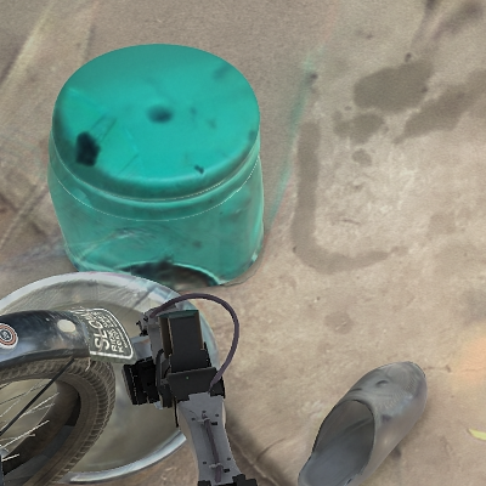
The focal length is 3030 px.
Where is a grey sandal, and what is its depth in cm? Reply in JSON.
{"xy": [346, 461], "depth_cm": 439.8}
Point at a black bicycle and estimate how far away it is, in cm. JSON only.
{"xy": [73, 360], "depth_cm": 386.9}
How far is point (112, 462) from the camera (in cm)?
440.8
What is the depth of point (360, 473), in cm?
436.5
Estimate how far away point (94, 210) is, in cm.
447.3
